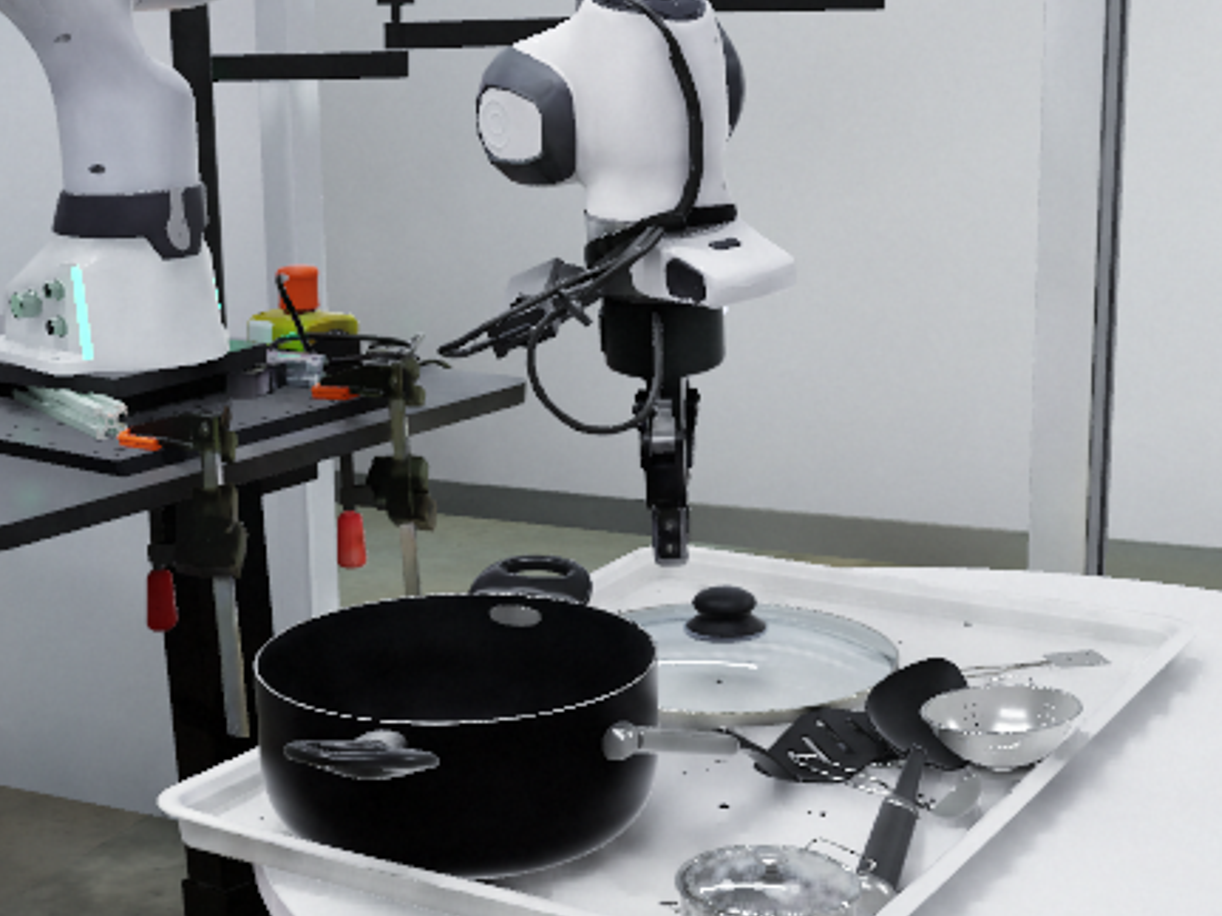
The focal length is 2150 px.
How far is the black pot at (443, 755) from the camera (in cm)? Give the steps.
Physical size ~ 23.8 cm
Edge pixels: (266, 791), (657, 673)
Size in pixels = sqrt((657 - 266)**2 + (791 - 673)**2) = 408 px
Depth = focal length * physical size / size in pixels = 2150 * 23.8 / 408 = 125.4 cm
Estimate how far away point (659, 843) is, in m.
1.27
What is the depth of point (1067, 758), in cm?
131.3
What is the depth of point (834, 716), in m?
1.44
